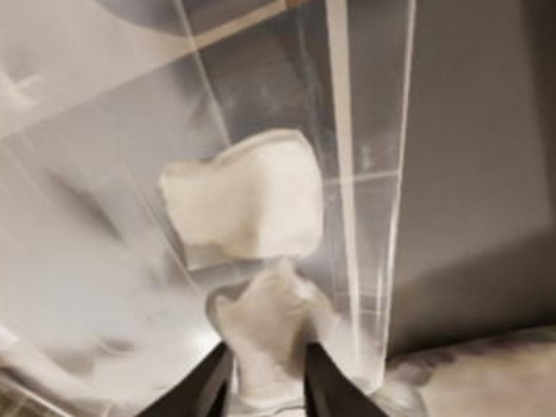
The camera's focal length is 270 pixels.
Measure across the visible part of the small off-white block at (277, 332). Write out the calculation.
Actual size ~ 4.1 cm
Opposite edges: (234, 354), (334, 305)
Size in the image = sqrt((334 - 234)**2 + (354 - 305)**2) = 111 px
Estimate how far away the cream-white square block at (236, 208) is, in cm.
11.9
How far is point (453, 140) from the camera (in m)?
0.140
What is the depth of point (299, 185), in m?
0.112
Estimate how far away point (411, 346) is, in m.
0.239
